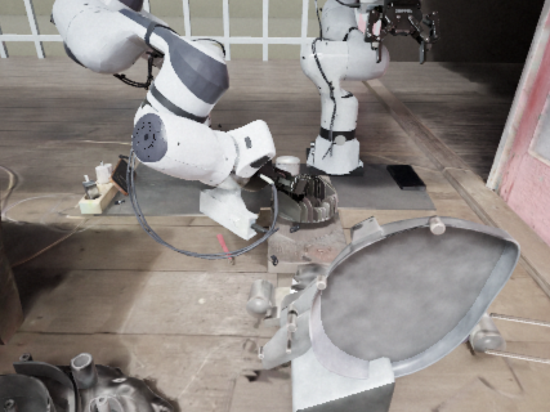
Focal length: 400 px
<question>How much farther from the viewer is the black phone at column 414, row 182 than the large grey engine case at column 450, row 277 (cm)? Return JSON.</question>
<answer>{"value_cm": 72.7}</answer>
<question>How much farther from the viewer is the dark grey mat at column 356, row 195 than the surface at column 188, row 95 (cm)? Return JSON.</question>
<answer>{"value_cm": 59.1}</answer>
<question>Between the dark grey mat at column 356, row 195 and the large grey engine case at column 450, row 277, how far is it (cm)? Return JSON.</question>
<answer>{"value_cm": 69.0}</answer>
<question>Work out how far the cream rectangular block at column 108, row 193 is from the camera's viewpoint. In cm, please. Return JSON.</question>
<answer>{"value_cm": 109.4}</answer>
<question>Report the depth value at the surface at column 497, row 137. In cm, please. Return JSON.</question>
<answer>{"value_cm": 164.1}</answer>
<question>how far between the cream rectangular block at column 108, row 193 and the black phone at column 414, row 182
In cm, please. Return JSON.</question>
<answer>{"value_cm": 89.2}</answer>
